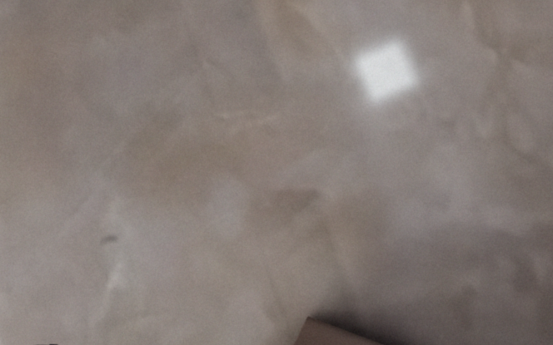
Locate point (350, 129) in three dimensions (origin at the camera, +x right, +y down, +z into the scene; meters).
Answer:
(0.021, -0.013, 0.224)

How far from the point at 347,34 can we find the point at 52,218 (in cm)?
10.5

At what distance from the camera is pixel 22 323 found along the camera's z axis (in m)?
0.232

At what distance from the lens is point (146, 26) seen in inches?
9.13

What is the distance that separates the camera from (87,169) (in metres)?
0.232

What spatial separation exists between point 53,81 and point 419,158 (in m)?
0.113

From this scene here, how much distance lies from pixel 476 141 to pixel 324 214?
0.156ft

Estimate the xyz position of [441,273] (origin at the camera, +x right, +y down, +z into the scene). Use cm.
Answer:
(4.7, 2.8, 21.9)

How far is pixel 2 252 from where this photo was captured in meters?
0.234

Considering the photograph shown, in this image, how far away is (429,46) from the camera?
0.222 meters

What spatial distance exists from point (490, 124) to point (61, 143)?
127 mm

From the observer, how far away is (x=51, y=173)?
233 millimetres

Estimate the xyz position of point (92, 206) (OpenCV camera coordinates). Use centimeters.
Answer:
(-5.6, 1.0, 23.1)

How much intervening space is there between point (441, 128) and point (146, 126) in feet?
0.284

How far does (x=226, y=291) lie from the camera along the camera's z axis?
0.741ft

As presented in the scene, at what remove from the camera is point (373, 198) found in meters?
0.222

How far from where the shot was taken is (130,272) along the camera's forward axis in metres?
0.229

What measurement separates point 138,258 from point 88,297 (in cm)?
1.9
